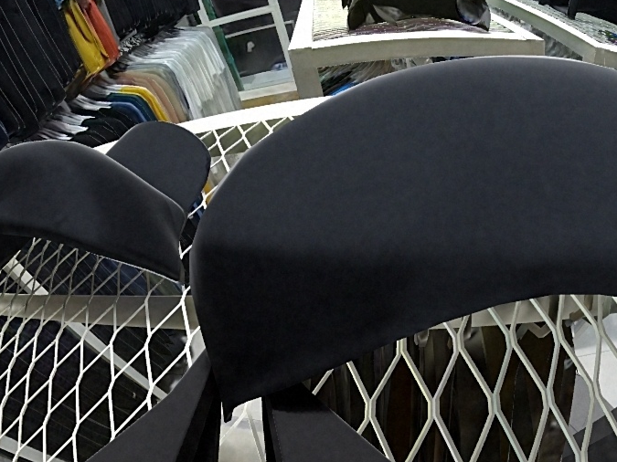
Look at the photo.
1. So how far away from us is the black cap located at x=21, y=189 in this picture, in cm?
15 centimetres
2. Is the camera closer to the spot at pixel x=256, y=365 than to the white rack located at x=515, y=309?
yes
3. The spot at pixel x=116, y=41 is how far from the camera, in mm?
1135 millimetres
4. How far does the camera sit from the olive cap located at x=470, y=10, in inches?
17 inches
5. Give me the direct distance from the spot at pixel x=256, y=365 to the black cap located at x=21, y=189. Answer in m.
0.18 metres
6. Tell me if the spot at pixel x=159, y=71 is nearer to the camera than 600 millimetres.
no
